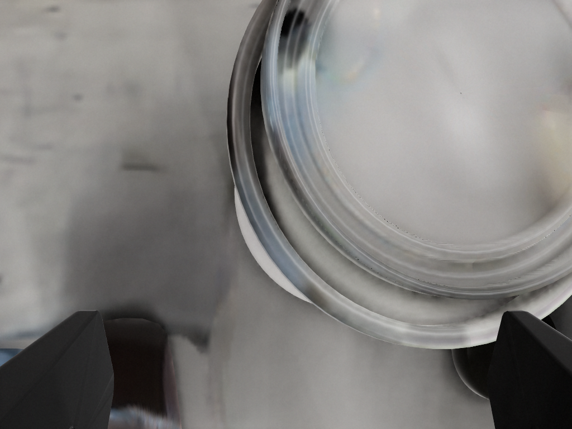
Is the surface at 450,225 nearer to the camera than the surface at 208,192, or the other way round?
the surface at 450,225

Which one is deeper in the image, the surface at 198,47 or the surface at 290,284?
the surface at 198,47

Need the farther of the surface at 375,258 and the surface at 503,304 from the camera.
the surface at 503,304

The surface at 114,336 — depth? A rough figure will do.
18 centimeters

